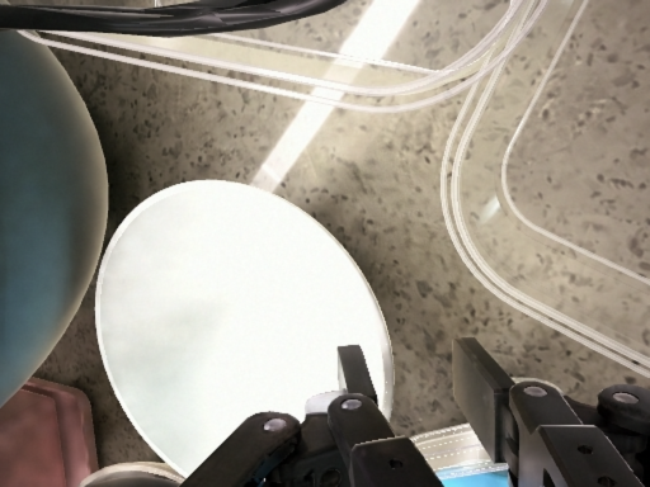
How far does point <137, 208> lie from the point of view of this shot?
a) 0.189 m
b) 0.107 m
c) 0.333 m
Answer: a
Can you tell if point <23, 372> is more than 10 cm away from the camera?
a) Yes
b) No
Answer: a
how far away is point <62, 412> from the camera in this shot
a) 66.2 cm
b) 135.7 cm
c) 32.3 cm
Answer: c
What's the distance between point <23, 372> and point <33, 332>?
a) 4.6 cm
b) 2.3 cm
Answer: b
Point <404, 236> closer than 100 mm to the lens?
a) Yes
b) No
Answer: b
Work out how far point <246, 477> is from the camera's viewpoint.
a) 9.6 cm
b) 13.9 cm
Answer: a
